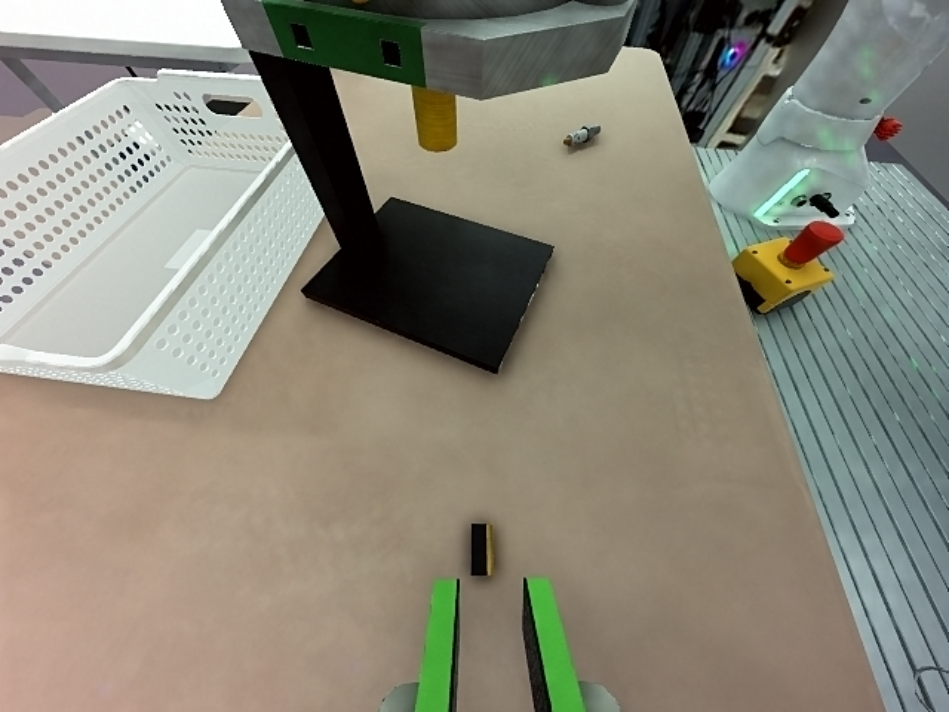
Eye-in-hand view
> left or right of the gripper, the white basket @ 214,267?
Left.
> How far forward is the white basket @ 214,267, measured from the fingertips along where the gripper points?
About 9.7 cm.
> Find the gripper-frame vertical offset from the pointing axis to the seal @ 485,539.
1.6 cm down.
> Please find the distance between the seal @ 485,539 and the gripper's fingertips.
About 5.6 cm.
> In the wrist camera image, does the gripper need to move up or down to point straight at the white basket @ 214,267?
Up.
